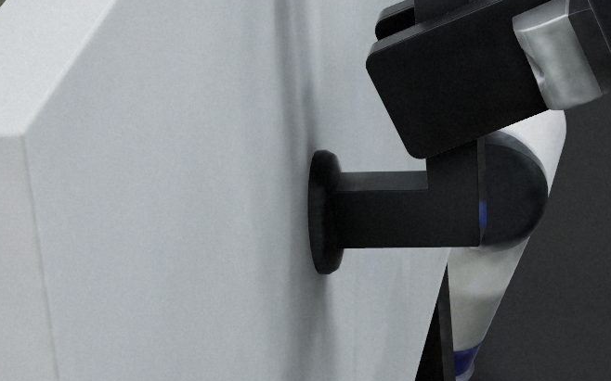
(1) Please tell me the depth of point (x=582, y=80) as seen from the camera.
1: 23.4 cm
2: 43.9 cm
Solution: 2
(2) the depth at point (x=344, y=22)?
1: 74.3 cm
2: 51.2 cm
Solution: 2
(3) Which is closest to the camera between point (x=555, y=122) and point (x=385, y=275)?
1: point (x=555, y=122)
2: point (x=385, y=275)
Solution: 2
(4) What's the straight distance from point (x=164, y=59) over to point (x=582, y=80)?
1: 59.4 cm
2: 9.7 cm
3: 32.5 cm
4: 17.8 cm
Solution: 2
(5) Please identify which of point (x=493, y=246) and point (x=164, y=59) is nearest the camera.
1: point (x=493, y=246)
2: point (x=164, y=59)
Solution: 2
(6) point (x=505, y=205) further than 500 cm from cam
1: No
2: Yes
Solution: 1
